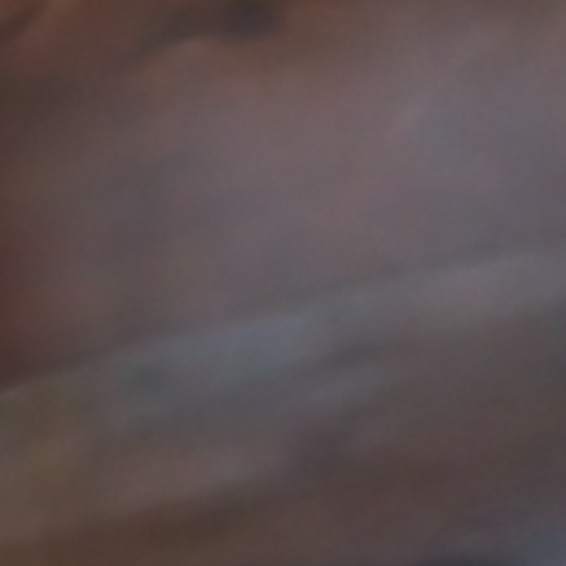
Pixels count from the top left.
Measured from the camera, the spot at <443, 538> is 4in away.
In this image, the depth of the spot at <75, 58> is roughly 5in.
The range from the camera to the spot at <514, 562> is 4in.
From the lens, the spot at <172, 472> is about 4in away.
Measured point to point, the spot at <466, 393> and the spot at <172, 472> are 2in apart.
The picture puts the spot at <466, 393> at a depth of 4in.
